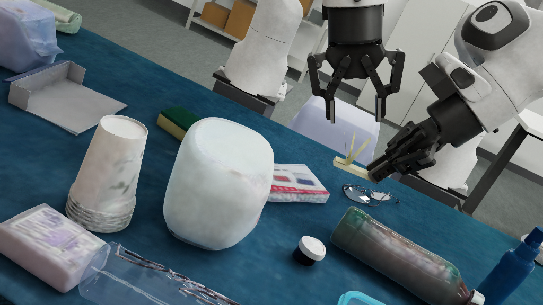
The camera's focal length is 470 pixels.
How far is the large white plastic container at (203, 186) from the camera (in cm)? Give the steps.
Physical size ≈ 11.3 cm
Opposite edges: (172, 169), (266, 201)
Apparent size = √((266 − 172)² + (201 − 169)²) = 99 px
Depth = focal length × physical size ÷ apparent size = 470 × 11.3 ÷ 99 = 53.6 cm
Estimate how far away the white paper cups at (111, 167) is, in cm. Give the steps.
Physical size ≈ 13.3 cm
Opposite edges: (92, 230), (127, 117)
Apparent size = √((127 − 92)² + (230 − 117)²) = 118 px
Depth = focal length × physical size ÷ apparent size = 470 × 13.3 ÷ 118 = 53.0 cm
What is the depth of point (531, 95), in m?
0.633
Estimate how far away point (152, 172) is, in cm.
67.7
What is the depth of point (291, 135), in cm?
101.8
